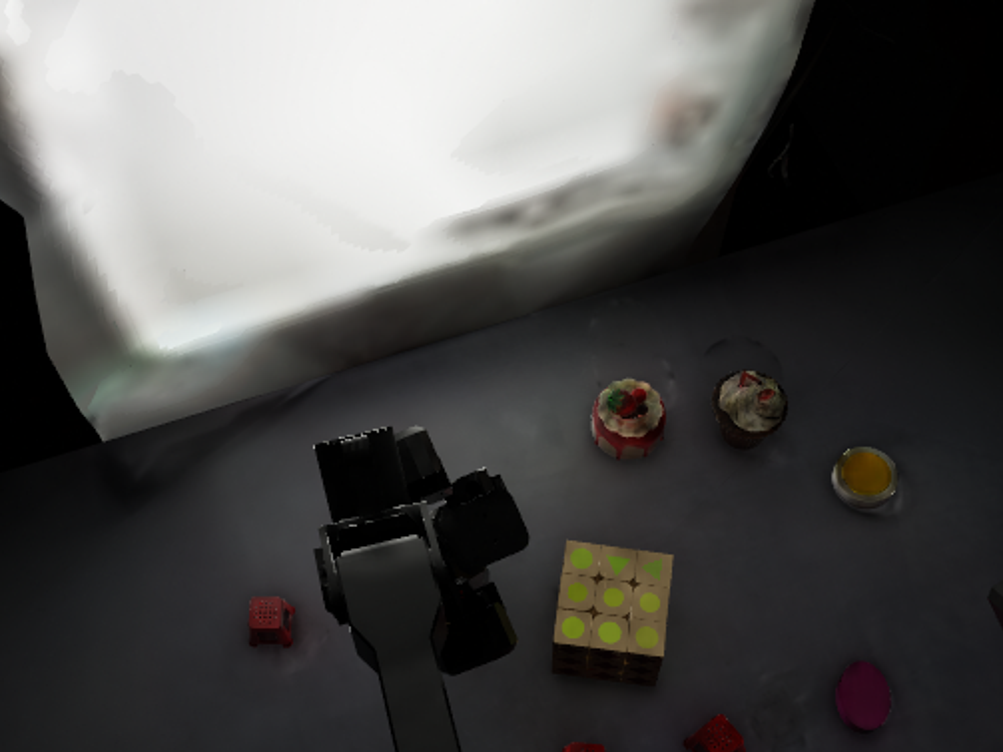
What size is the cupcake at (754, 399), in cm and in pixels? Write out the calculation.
Real size: about 6.7 cm
Edges: (719, 427), (777, 381)
Size in the image = sqrt((777 - 719)^2 + (427 - 381)^2) = 74 px
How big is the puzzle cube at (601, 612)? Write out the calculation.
Real size: about 8.7 cm
Edges: (556, 606), (665, 621)
Size in the image = sqrt((665 - 556)^2 + (621 - 606)^2) = 110 px
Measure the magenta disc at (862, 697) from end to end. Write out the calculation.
Real size: about 4.8 cm
Edges: (841, 676), (885, 719)
Size in the image = sqrt((885 - 841)^2 + (719 - 676)^2) = 62 px
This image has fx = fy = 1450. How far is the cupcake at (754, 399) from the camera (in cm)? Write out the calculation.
Depth = focal length * real size / size in the image = 1450 * 6.7 / 74 = 131.3 cm
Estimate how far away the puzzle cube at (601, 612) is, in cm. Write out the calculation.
Depth = focal length * real size / size in the image = 1450 * 8.7 / 110 = 114.7 cm
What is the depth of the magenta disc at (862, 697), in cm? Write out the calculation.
Depth = focal length * real size / size in the image = 1450 * 4.8 / 62 = 112.3 cm
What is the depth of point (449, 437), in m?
1.345
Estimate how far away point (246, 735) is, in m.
1.234
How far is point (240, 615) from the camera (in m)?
1.283
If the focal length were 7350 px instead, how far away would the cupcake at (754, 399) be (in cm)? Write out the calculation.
Depth = focal length * real size / size in the image = 7350 * 6.7 / 74 = 665.5 cm
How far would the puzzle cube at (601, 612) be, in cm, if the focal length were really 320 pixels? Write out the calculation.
Depth = focal length * real size / size in the image = 320 * 8.7 / 110 = 25.3 cm
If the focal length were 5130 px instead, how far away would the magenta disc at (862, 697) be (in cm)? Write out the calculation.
Depth = focal length * real size / size in the image = 5130 * 4.8 / 62 = 397.2 cm
